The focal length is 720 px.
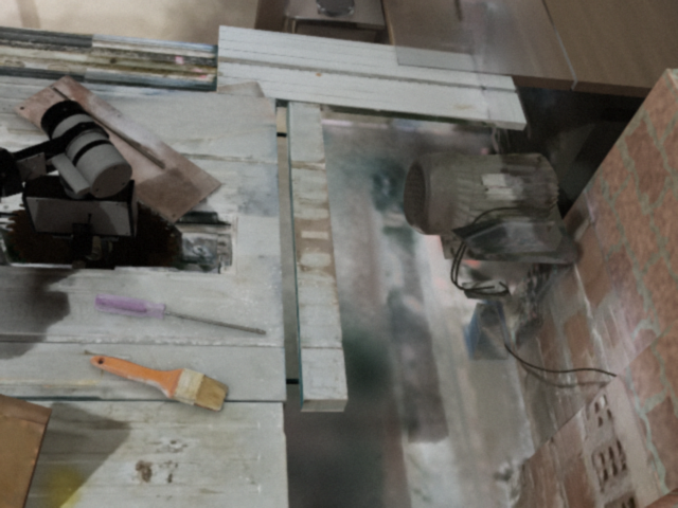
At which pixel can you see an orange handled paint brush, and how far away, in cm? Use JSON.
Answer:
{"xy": [179, 384], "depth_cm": 94.7}

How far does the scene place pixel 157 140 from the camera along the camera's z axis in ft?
3.97

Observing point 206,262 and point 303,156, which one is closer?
point 206,262

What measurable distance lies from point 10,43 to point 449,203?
92.4cm

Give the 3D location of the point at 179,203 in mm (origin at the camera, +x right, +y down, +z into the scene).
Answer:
(-253, -80, 1140)

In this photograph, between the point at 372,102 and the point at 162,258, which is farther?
the point at 372,102

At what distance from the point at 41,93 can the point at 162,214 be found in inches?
13.06

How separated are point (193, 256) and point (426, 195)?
595mm

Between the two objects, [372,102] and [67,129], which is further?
[372,102]

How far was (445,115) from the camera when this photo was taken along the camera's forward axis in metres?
1.41

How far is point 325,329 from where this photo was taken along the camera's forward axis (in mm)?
1051

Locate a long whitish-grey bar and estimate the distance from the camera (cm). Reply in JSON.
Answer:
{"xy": [315, 378], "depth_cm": 99.9}

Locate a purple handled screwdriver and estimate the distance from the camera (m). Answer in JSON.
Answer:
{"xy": [106, 304], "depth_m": 0.991}

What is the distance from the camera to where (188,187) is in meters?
1.16

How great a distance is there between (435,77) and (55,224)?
2.693ft

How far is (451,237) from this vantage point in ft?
5.48

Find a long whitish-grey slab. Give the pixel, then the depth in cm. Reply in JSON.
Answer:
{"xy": [280, 65], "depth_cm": 140.6}

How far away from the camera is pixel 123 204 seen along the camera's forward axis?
97.9 cm

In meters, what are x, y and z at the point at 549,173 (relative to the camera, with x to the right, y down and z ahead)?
(0.473, -0.182, 1.614)

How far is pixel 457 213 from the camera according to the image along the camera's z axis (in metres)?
1.56

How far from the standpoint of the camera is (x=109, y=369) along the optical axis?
94.8cm
